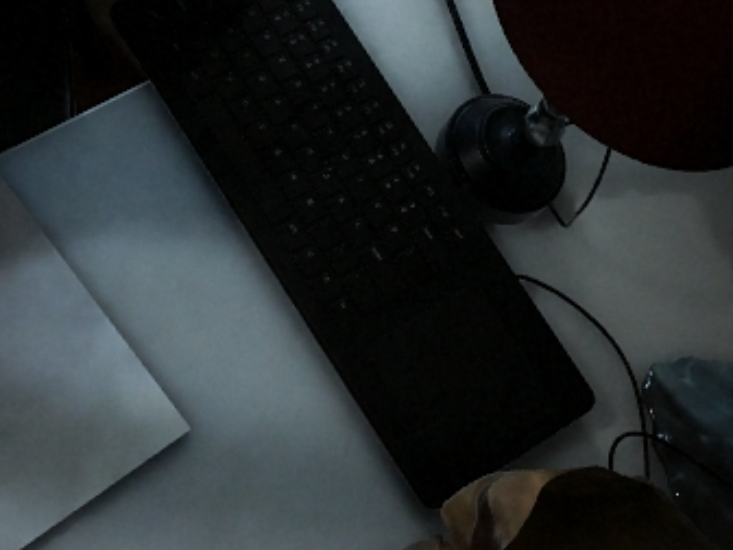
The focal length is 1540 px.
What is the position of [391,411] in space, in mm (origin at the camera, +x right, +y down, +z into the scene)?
(15, 82, 922)

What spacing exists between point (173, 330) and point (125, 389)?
0.051 meters

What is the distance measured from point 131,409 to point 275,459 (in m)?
0.090

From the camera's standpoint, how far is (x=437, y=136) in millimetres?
1027

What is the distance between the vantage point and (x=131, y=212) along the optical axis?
927 millimetres

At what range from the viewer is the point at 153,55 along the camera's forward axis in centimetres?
95.7

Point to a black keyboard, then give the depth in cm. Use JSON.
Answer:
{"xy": [337, 151], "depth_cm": 97.1}

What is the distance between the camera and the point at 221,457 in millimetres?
888

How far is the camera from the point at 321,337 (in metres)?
0.925

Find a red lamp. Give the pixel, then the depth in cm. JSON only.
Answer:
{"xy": [692, 33], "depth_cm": 75.7}

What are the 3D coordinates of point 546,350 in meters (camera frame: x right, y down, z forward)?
(0.113, 0.047, 0.966)

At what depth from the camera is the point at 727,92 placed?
0.783 m

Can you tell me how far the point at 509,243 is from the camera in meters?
1.015

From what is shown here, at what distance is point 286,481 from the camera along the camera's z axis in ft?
2.942
